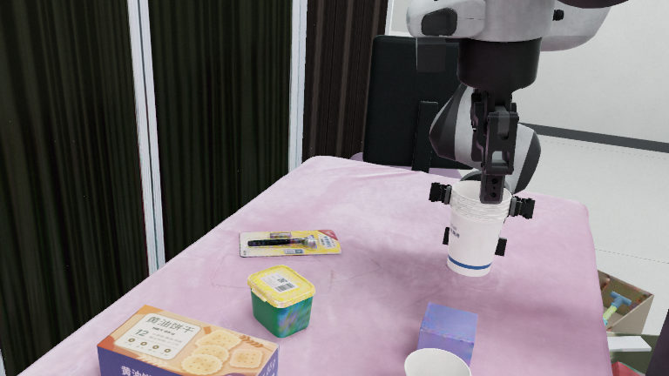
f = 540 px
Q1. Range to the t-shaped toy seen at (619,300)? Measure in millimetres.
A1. 1600 millimetres

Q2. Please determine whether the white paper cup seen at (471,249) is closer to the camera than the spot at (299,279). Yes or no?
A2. Yes

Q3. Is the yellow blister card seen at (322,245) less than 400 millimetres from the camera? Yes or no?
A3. No

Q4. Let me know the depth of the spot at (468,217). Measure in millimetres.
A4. 645 millimetres

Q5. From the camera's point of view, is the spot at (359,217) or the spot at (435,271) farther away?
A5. The spot at (359,217)

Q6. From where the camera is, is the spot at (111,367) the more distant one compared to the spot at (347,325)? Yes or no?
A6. No

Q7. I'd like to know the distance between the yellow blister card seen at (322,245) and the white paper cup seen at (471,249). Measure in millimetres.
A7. 405 millimetres

